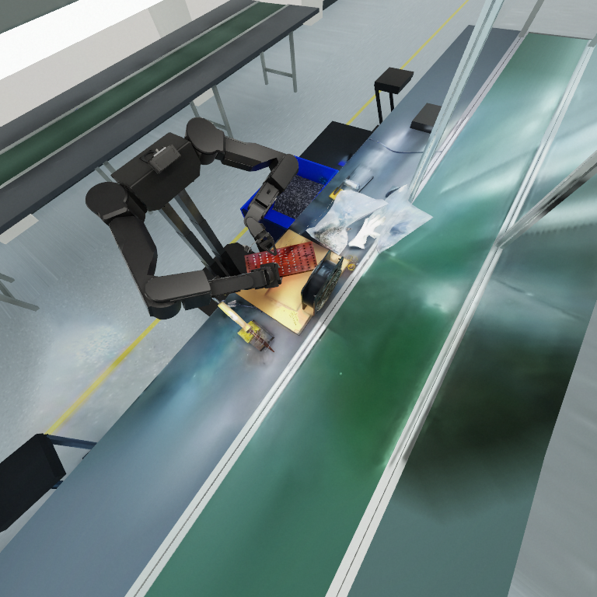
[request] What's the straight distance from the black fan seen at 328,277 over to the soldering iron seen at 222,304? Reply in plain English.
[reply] Estimated: 0.396 meters.
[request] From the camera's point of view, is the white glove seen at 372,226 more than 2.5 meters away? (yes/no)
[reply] No.
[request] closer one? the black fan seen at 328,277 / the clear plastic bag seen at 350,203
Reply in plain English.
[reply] The black fan, it seems.
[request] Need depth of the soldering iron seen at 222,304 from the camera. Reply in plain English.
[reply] Its depth is about 0.806 meters.
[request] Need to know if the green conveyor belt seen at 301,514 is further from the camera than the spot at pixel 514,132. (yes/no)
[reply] No.
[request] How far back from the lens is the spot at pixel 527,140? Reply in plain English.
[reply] 1.297 meters or so.
